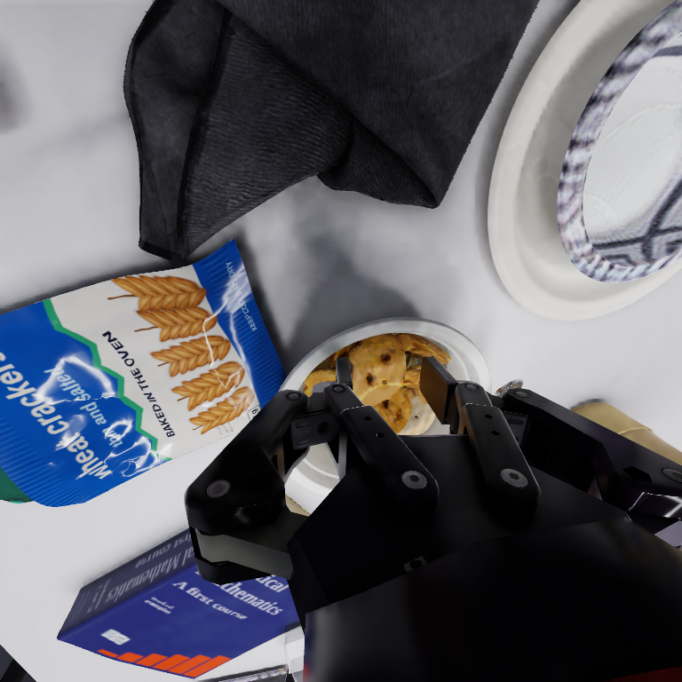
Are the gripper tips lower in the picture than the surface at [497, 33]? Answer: yes
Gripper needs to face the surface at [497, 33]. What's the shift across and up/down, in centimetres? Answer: right by 5.0, then up by 16.5
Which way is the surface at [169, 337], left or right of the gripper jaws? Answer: left
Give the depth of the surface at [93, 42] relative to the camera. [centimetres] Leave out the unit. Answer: 13.5
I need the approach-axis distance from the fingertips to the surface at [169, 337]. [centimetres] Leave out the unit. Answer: 1.9
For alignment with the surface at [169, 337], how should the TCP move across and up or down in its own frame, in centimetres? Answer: left by 12.9, then up by 1.7
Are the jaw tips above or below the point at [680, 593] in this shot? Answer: above
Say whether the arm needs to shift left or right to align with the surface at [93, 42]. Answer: left
